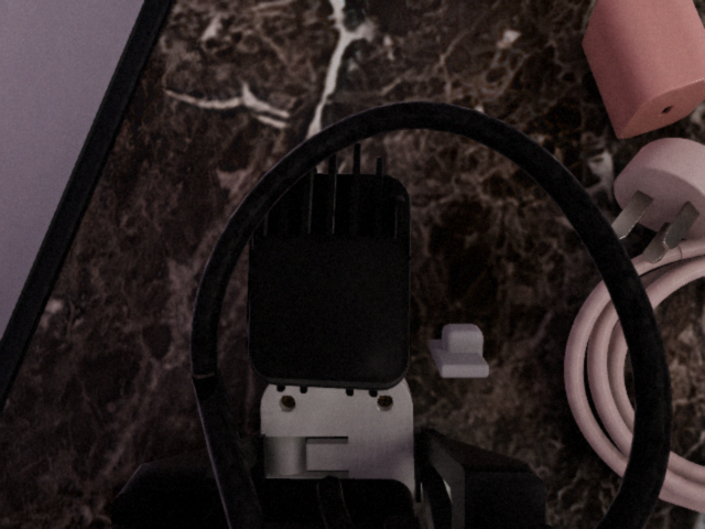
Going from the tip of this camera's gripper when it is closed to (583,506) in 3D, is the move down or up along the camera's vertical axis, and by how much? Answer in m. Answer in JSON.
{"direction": "down", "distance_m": 0.021}

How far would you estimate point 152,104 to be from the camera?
0.263m

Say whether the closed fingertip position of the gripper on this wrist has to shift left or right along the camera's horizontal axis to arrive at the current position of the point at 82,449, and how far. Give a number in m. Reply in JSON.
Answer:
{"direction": "left", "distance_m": 0.129}

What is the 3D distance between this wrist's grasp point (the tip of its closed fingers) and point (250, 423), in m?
0.051

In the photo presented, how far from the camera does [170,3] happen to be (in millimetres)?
298

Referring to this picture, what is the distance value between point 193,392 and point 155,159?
0.118 m

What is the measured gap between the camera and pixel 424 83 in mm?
230

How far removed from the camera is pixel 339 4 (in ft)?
0.800

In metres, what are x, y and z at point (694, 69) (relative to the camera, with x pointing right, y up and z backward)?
(0.110, 0.062, -0.164)

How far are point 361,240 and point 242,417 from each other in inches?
6.26

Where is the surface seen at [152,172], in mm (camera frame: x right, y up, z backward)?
(-101, 47, -259)

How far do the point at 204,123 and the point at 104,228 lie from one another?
75mm

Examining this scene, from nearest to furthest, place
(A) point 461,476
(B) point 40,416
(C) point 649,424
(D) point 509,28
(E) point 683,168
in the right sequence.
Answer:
(C) point 649,424 < (A) point 461,476 < (E) point 683,168 < (D) point 509,28 < (B) point 40,416

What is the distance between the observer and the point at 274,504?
0.115 meters

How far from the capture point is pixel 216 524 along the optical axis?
11.0 centimetres

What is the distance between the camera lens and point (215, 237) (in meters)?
0.246

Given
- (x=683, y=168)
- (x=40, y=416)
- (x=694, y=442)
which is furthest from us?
(x=40, y=416)

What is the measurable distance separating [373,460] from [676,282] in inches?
4.96

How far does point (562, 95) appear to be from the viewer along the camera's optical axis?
21.5cm

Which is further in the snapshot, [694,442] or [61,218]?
[61,218]

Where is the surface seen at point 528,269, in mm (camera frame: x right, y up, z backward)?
(72, -2, -210)

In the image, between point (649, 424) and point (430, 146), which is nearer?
point (649, 424)

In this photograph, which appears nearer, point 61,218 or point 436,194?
point 436,194

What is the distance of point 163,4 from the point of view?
0.973ft

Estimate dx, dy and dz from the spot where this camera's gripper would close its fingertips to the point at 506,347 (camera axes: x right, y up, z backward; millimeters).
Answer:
(67, 38, -6)

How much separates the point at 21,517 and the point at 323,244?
0.257 m
